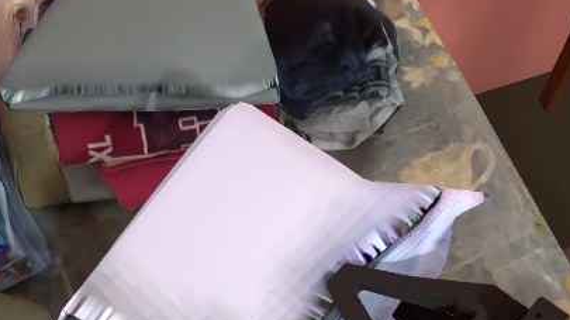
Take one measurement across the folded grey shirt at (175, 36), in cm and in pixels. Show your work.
Real span ≈ 22.0 cm
Edges: (26, 38), (267, 35)
Apparent span = √((267 - 26)² + (38 - 35)²) = 241 px
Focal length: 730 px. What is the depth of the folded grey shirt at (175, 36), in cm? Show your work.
Distance from the camera = focal length × real span / apparent span = 730 × 22.0 / 241 = 66.6 cm
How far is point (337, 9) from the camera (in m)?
0.752
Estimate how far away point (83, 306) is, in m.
0.346
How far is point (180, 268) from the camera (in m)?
0.353
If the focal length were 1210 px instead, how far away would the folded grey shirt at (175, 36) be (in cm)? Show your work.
Distance from the camera = focal length × real span / apparent span = 1210 × 22.0 / 241 = 110.5 cm
